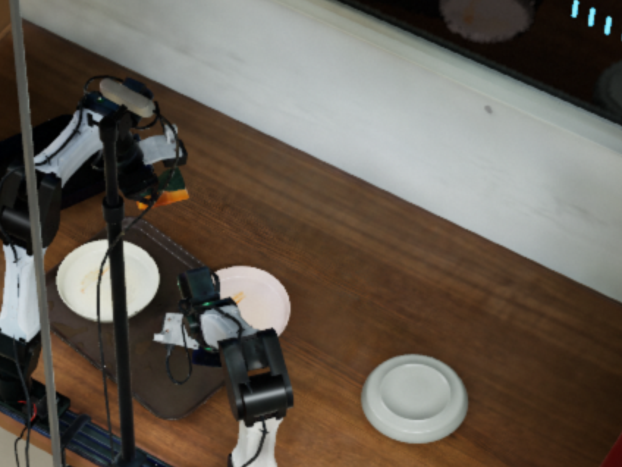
Edge to edge, the light grey plate at [399, 392] spans 0.18 m.
Seen from the camera, the light grey plate at [399, 392] lies at a depth of 4.37 m.
